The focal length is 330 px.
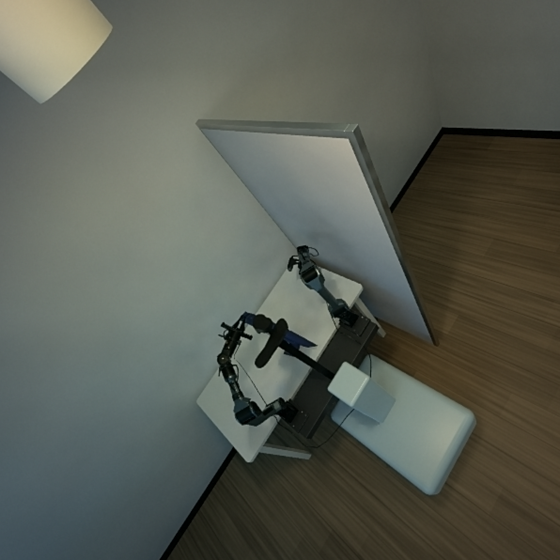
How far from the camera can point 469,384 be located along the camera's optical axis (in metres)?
2.065

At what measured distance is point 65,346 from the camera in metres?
1.531

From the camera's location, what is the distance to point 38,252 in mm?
1343

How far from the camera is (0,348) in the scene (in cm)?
136.7

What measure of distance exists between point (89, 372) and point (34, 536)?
96.9cm

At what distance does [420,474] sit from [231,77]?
2.242 metres

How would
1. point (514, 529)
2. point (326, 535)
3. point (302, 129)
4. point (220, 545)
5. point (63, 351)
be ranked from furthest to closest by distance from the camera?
point (220, 545), point (326, 535), point (514, 529), point (63, 351), point (302, 129)

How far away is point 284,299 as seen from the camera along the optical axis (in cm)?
220.7

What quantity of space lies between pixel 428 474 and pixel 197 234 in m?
1.763

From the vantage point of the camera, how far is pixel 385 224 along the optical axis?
1282mm

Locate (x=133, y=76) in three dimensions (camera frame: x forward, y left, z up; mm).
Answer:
(1360, 589, 821)

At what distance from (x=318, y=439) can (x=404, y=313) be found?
3.706 feet

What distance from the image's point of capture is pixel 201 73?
152.8 cm

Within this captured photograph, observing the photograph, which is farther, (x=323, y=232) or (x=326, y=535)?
(x=326, y=535)

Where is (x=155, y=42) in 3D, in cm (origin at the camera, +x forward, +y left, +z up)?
(137.1, 50.5, 96.5)

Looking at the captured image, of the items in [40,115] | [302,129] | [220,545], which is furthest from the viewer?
[220,545]

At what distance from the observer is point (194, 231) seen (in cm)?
176.8

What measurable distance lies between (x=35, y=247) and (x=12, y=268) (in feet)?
0.363

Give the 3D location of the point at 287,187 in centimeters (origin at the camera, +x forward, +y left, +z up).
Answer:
(155.5, -3.9, 43.4)

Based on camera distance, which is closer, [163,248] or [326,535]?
[163,248]

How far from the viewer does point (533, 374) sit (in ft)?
6.307

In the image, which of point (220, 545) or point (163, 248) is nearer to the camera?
point (163, 248)

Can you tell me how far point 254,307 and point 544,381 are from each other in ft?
5.955
